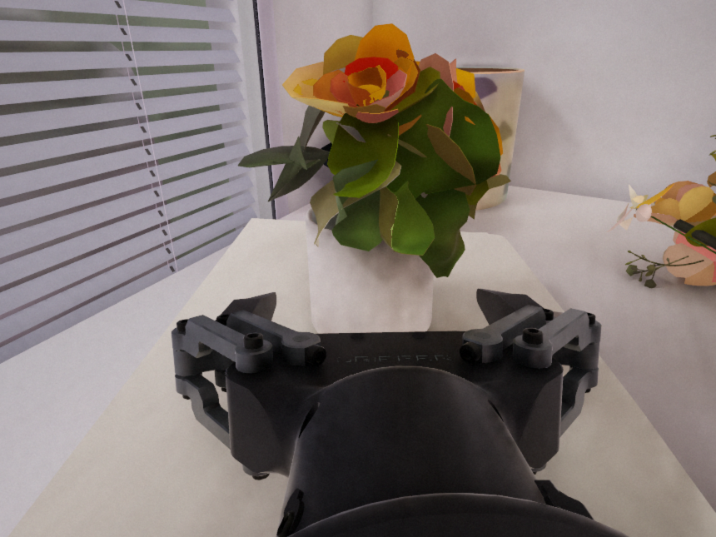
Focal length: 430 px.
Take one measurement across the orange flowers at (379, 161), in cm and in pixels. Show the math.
True size ≈ 12.9 cm
Edge pixels: (309, 288), (439, 55)
Size in the image = √((439 - 309)² + (288 - 55)²) = 267 px
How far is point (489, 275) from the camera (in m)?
0.310
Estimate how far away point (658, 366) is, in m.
0.323
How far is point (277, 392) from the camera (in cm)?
10.7
